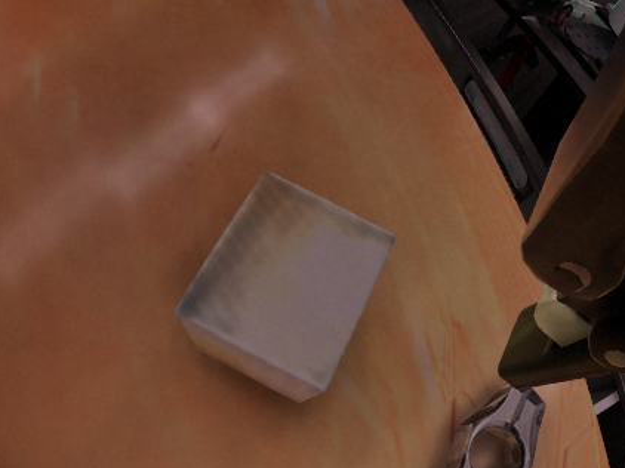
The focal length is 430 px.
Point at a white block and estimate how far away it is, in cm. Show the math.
Position in the image: (253, 292)
Edge pixels: (211, 250), (356, 323)
Apparent span = sqrt((356 - 211)**2 + (323 - 250)**2) = 162 px
Actual span ~ 3.9 cm
Depth = focal length * actual span / apparent span = 430 * 3.9 / 162 = 10.4 cm
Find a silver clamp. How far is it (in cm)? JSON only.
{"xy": [495, 416], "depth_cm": 13.6}
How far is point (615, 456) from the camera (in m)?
1.045
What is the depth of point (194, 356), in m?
0.139
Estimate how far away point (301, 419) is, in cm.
13.7
